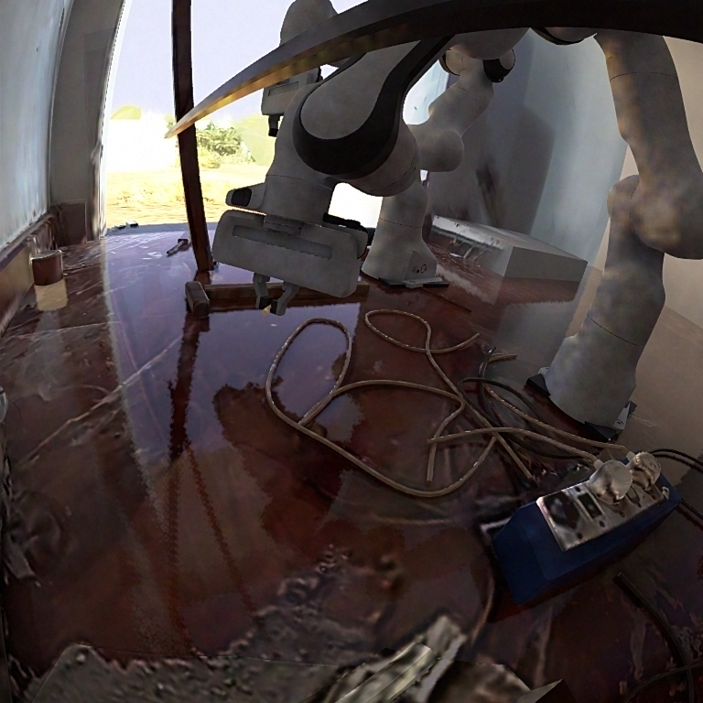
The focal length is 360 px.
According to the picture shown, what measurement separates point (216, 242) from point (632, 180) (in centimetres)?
60.2

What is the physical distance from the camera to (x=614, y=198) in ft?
1.350

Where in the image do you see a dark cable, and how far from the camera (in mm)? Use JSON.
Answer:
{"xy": [639, 596], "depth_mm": 209}

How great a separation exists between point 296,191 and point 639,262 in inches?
18.96

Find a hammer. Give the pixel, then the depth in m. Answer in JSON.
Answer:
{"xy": [240, 289], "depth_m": 0.612}

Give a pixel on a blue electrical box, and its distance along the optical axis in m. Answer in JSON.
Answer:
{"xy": [539, 563], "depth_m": 0.210}

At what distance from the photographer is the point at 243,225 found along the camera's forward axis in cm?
41.9

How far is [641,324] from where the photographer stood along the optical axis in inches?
15.07

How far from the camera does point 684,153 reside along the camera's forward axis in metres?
0.255

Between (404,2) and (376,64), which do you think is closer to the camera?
(404,2)

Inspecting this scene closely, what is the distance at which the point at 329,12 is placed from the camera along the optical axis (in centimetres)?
44.0

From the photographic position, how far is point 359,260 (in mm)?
412

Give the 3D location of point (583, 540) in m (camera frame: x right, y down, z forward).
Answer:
(0.188, 0.153, 0.218)

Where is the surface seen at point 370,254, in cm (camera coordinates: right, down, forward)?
(4.6, -24.0, 86.0)

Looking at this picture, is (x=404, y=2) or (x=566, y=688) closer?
(x=404, y=2)

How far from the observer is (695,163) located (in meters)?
0.252

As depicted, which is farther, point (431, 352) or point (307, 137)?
point (431, 352)

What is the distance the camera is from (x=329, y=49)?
7.8cm

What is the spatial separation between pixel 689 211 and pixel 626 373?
0.834 ft

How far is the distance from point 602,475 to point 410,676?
9.20 inches
